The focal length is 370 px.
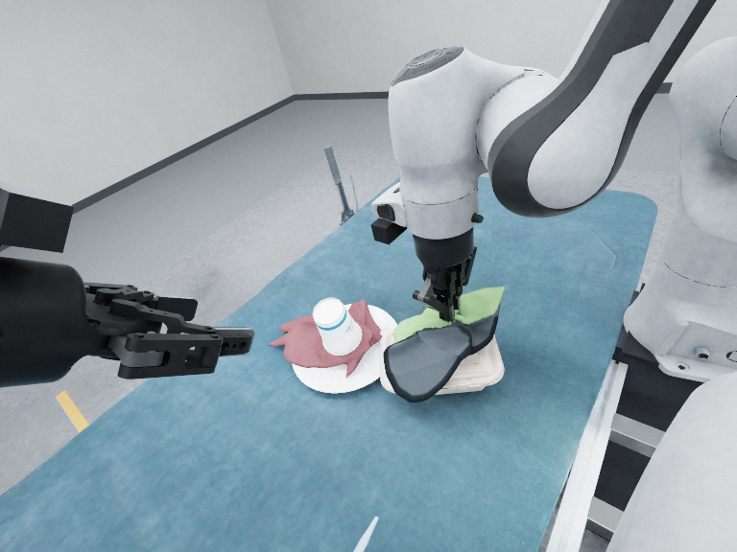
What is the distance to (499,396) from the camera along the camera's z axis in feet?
1.818

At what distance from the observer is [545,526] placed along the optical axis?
427 millimetres

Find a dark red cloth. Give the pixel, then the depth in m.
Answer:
(296, 342), 0.687 m

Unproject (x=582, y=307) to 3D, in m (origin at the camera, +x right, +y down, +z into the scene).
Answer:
(0.373, 0.054, 0.649)

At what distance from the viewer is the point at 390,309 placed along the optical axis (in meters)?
0.739

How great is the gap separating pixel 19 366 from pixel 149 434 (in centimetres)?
51.4

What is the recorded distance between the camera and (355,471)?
51.2 centimetres

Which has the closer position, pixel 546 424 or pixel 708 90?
pixel 708 90

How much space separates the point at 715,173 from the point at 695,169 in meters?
0.020

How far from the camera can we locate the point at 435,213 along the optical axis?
1.314 feet

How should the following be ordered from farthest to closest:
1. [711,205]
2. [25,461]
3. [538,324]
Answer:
1. [25,461]
2. [538,324]
3. [711,205]

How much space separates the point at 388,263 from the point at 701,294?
540 millimetres

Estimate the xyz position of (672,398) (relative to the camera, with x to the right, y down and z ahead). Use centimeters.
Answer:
(47.2, 19.0, 57.8)

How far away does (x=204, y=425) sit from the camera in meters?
0.618

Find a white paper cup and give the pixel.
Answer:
[332,314]

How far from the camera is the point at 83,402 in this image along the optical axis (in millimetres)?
1730

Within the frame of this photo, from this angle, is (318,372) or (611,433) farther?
(318,372)

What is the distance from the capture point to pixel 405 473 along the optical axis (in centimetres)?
49.8

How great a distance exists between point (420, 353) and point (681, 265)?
35.1cm
